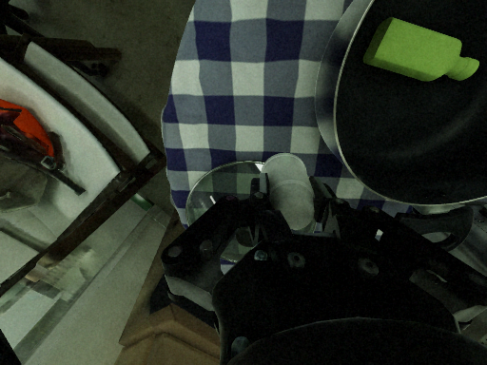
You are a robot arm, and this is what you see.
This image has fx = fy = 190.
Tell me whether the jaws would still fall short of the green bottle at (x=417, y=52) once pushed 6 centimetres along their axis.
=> yep
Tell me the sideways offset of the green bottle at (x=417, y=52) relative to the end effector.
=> right by 141 millimetres
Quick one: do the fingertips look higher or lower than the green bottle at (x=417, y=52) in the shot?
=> lower
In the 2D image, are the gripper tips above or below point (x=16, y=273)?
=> above
